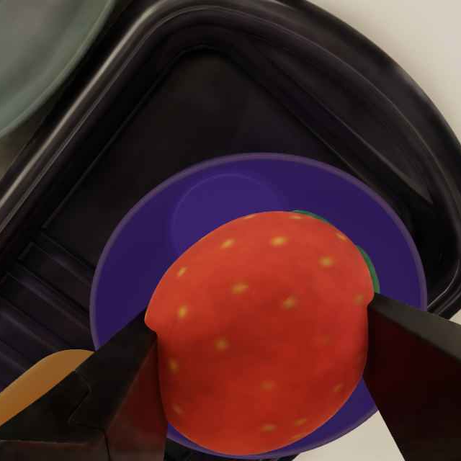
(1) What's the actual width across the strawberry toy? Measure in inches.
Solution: 1.6 in
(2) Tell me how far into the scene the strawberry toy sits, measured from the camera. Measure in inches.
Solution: 3.2 in
